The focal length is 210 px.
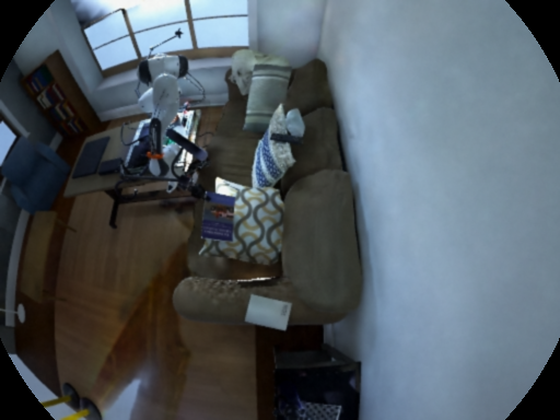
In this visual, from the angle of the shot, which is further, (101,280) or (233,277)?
(101,280)

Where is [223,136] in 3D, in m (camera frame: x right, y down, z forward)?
(-0.454, -0.594, 1.597)

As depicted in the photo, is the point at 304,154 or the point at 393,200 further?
the point at 304,154

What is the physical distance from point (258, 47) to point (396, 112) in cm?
183.5

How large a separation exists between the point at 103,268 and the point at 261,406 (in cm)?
191.0

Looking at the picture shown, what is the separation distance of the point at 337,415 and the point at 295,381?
0.292 meters

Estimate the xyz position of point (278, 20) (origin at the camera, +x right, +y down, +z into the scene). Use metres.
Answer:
(-0.016, -1.806, 1.449)

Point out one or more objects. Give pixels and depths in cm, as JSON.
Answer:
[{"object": "seat cushion", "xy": [237, 108], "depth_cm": 173.2}, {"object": "grey striped pillow", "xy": [269, 80], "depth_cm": 150.9}, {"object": "white notepad", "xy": [259, 314], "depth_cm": 85.7}, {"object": "cream blanket", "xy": [244, 79], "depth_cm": 160.4}, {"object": "book", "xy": [223, 217], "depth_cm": 101.8}]

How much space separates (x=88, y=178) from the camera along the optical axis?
109.6 centimetres

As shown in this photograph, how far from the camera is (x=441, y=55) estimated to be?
0.350 meters

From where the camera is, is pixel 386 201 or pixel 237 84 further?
pixel 237 84

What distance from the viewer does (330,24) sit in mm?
1220

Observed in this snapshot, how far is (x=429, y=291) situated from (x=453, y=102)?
523 millimetres

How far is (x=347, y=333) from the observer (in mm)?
1070

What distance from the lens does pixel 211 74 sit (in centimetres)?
202.6

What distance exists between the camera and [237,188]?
1168 millimetres

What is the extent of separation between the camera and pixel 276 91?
1.527 meters

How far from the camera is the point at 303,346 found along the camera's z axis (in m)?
1.411
